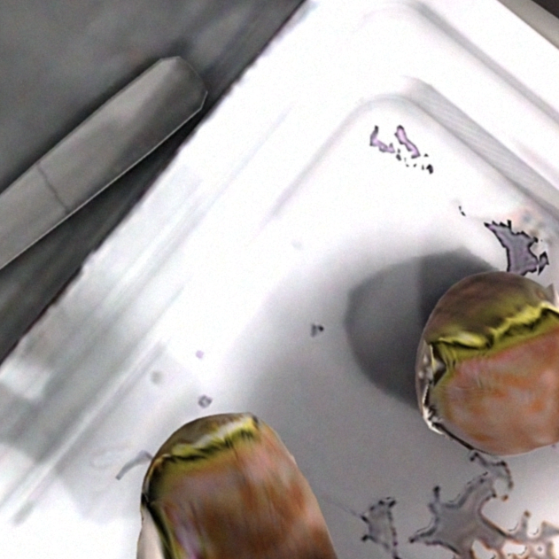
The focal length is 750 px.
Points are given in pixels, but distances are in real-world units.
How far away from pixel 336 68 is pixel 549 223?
8.0 centimetres

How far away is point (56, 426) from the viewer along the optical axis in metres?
0.203

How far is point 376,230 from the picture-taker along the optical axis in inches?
8.90

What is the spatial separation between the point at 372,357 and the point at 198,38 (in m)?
0.117

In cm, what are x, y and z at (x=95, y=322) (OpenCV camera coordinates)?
(-4.8, 1.1, 19.8)

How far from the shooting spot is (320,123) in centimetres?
20.4

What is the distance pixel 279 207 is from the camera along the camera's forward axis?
0.227 m

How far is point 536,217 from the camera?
22.5 cm

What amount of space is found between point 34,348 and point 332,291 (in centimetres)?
8.6

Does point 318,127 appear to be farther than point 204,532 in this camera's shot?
Yes

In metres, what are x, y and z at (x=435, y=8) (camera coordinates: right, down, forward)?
(0.041, -0.072, 0.197)

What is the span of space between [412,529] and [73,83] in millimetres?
176

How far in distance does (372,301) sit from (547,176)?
0.061 m

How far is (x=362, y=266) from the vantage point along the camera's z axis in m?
0.226

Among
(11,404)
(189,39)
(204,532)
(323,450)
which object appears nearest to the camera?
(204,532)

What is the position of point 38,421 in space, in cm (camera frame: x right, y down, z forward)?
(-6.5, 3.8, 20.3)

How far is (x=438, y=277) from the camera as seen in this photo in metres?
0.225

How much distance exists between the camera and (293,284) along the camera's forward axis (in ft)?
0.742

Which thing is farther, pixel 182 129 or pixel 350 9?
pixel 182 129

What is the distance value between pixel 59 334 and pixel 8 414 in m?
0.025

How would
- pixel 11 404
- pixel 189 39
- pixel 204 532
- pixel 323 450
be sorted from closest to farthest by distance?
pixel 204 532, pixel 11 404, pixel 323 450, pixel 189 39

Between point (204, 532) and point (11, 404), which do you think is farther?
point (11, 404)

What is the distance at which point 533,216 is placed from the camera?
0.225 metres
